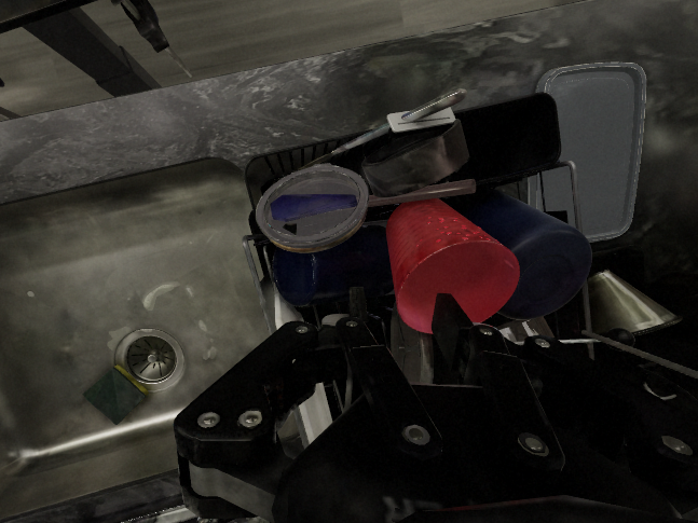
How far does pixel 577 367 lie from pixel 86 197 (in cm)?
59.0

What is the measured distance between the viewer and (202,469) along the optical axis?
72 mm

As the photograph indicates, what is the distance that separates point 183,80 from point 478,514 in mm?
1451

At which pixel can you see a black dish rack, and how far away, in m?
(565, 319), 0.332 m

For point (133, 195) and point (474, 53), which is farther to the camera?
point (133, 195)

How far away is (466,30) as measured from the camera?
434 mm

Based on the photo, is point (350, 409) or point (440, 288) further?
point (440, 288)

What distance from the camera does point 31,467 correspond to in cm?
52.0

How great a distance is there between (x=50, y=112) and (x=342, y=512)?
51.1cm

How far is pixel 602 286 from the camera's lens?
45.6cm

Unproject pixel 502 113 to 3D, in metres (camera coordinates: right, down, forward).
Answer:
(0.144, -0.138, 0.325)

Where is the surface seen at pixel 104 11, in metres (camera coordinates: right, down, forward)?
(-0.822, -0.833, 1.126)

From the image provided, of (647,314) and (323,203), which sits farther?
(647,314)

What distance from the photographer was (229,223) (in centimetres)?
55.1

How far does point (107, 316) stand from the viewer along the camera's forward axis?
1.769ft

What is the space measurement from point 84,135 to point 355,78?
327mm

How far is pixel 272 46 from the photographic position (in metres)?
1.21

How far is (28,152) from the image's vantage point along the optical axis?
37.5 centimetres

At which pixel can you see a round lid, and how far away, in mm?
[310, 223], 251 mm
